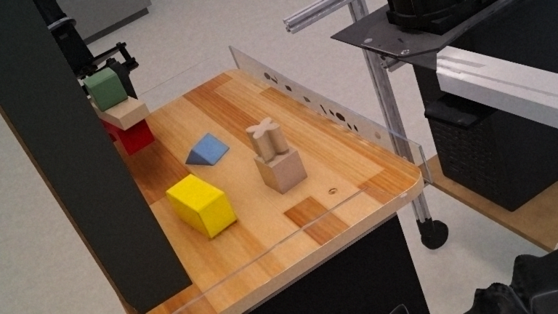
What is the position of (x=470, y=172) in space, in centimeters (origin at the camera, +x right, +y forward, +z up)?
(29.2, 106.1, -2.4)

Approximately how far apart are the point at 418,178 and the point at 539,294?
152mm

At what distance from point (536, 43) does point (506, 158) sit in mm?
163

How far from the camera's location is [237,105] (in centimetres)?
77.8

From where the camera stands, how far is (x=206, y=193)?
1.908 feet

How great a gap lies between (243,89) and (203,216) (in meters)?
0.273

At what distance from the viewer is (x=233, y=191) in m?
0.630

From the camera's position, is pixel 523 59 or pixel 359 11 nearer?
pixel 523 59

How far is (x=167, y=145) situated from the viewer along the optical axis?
2.481ft

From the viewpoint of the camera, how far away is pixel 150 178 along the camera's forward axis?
70.7cm

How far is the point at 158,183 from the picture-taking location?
0.692 metres

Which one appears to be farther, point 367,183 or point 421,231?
point 421,231

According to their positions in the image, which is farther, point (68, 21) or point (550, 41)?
point (550, 41)

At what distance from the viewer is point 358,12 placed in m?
1.025

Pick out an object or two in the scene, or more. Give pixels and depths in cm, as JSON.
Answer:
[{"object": "yellow block", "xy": [195, 196], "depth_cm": 58.4}, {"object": "natural wood cube", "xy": [279, 178], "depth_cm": 59.0}, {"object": "green block", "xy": [101, 88], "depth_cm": 64.7}, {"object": "blue triangular block", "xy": [200, 152], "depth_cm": 68.5}, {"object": "wooden plus-shaped block", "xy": [275, 139], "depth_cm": 58.5}]

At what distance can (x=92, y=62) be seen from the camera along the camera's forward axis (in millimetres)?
691

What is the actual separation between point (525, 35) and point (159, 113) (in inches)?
19.17

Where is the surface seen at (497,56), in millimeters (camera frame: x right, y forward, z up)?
(284, 906, 131)
